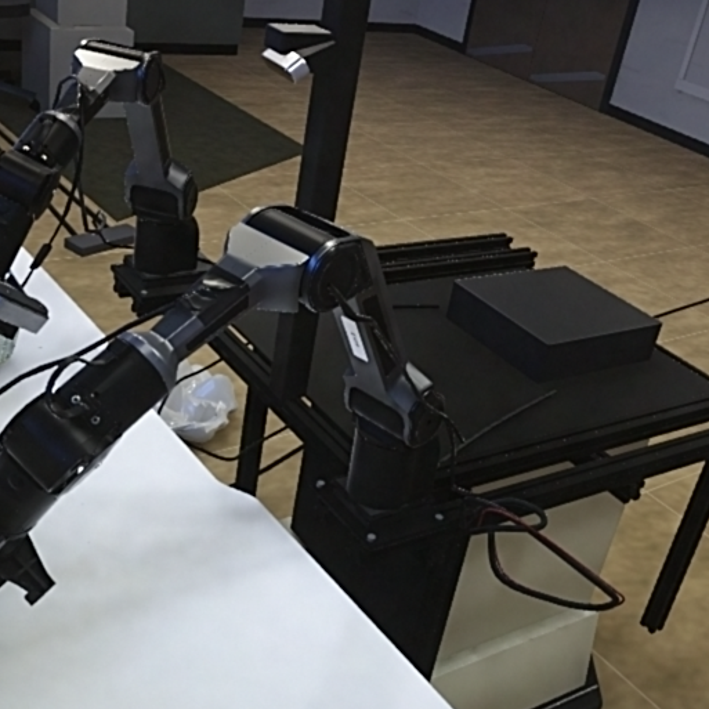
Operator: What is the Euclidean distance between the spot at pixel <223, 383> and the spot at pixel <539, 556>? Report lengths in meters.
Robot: 1.20 metres
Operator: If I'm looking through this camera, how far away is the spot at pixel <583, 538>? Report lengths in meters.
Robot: 1.68 metres
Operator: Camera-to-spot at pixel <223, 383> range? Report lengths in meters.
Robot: 2.62 metres
